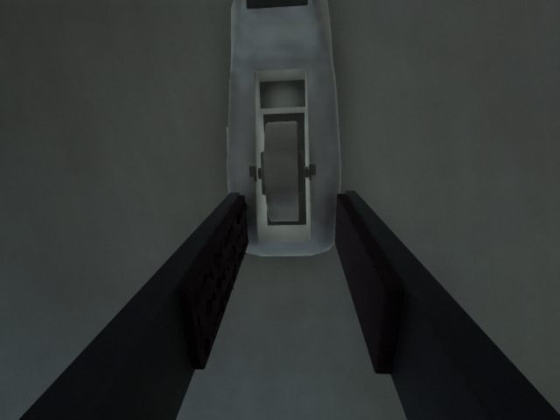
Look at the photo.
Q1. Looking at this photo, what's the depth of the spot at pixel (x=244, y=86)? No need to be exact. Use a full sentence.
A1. Relative to the camera, the spot at pixel (x=244, y=86) sits at a depth of 11 cm.

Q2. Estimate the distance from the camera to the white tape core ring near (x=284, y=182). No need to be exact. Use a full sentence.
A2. The white tape core ring near (x=284, y=182) has a depth from the camera of 10 cm.

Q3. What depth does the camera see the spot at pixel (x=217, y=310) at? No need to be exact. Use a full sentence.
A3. The photo places the spot at pixel (x=217, y=310) at a depth of 6 cm.

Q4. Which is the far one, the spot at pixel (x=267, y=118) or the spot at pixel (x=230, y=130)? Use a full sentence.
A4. Of the spot at pixel (x=267, y=118) and the spot at pixel (x=230, y=130), the one farther from the camera is the spot at pixel (x=267, y=118).

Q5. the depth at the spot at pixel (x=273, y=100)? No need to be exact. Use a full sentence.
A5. From the lens, the spot at pixel (x=273, y=100) is about 13 cm away.

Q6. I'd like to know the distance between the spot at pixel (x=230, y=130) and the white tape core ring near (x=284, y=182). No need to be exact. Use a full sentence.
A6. A string stretched from the spot at pixel (x=230, y=130) to the white tape core ring near (x=284, y=182) would measure 4 cm.

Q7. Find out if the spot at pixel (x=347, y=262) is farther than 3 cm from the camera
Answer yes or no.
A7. yes

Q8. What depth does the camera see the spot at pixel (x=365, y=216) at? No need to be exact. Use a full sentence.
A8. The distance from the camera to the spot at pixel (x=365, y=216) is 7 cm.

